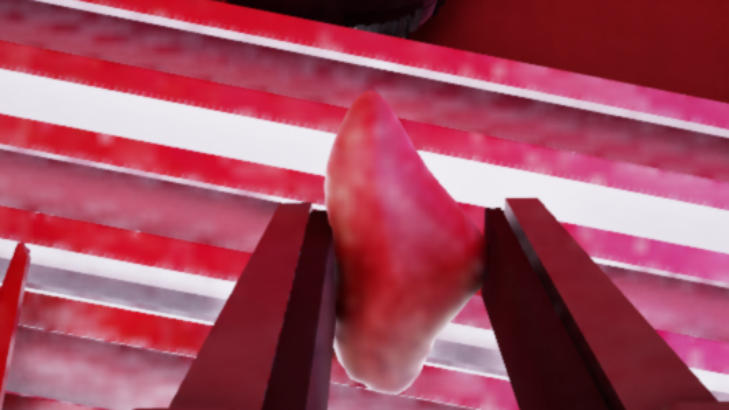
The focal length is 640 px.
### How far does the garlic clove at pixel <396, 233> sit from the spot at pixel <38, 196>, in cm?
10.0 cm

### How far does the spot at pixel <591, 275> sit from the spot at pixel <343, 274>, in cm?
2.8 cm

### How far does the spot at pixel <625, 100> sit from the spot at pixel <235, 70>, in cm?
8.7 cm

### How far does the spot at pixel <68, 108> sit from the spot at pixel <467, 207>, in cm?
9.2 cm

